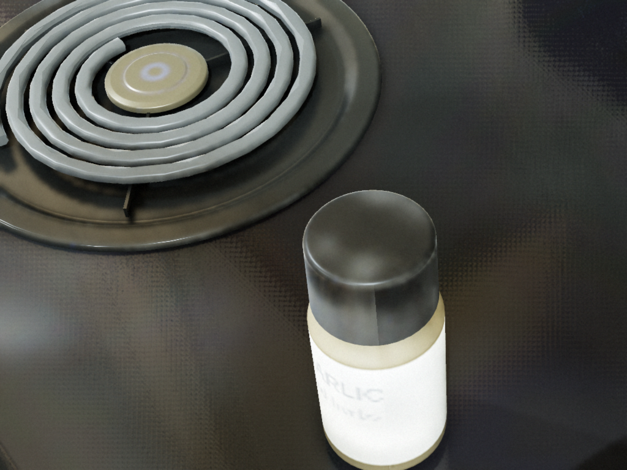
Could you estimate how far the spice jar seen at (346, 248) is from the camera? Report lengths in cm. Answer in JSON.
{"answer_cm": 32.9}

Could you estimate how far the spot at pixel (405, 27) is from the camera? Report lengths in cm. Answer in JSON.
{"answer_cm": 55.5}

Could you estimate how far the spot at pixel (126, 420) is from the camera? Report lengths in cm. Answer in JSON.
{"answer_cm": 41.2}

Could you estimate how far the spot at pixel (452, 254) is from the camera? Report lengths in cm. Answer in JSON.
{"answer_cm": 45.1}

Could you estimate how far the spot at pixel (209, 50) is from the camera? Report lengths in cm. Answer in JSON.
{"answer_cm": 55.7}

